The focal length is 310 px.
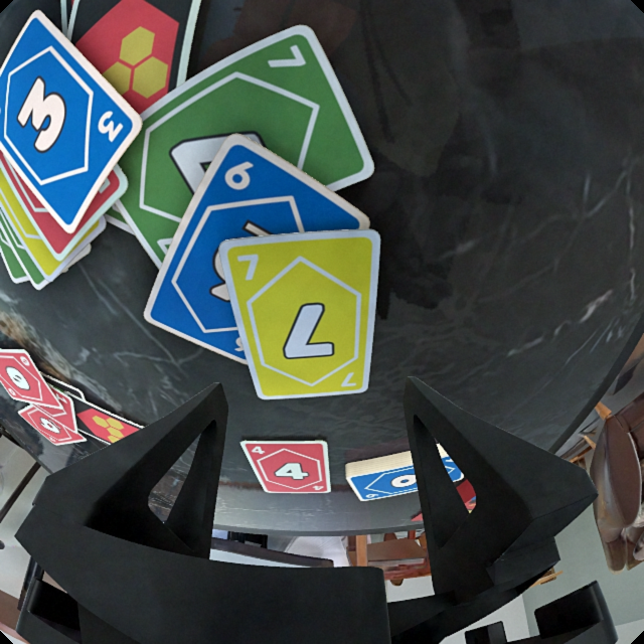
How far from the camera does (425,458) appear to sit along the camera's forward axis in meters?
0.09

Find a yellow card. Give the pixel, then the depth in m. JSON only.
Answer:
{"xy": [296, 283], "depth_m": 0.111}

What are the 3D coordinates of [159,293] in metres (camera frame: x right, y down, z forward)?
(-0.065, -0.011, 0.111)

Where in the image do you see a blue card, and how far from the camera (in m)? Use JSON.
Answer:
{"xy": [242, 192], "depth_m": 0.089}

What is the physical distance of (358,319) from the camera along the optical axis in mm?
123

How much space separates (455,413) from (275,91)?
0.11 meters

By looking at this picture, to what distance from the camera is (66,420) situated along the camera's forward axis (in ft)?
0.57

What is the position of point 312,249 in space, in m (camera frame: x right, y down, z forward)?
(-0.003, -0.025, 0.102)

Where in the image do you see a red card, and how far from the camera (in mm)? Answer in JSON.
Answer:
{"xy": [280, 459], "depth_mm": 194}

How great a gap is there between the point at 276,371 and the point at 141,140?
0.363ft

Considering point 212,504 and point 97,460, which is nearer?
point 97,460

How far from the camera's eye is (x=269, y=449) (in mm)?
186

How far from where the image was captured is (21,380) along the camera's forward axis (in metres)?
0.15

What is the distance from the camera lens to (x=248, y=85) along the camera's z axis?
2.80 inches

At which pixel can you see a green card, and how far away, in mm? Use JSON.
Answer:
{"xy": [35, 278], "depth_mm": 106}

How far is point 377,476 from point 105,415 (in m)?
0.20

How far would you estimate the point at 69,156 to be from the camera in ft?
0.23

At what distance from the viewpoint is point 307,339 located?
0.420ft

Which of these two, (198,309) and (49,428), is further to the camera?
(49,428)

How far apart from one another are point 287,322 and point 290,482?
0.518ft

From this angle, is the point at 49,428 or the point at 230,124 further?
the point at 49,428
